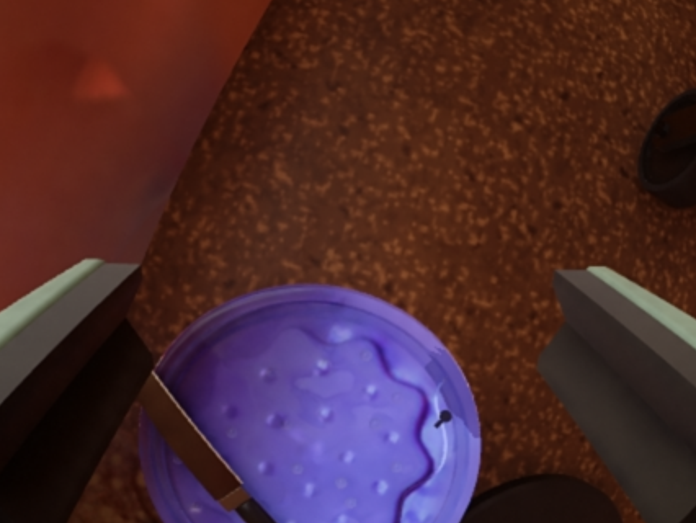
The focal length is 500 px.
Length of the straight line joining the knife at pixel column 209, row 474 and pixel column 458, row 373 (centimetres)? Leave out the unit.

17

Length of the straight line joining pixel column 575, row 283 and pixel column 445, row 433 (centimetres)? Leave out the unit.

25

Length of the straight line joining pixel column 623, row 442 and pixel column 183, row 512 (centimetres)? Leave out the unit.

31

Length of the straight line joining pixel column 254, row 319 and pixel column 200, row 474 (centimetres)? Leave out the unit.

11

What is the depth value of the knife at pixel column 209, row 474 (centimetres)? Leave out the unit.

29

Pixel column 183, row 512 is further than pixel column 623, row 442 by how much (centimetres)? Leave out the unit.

23

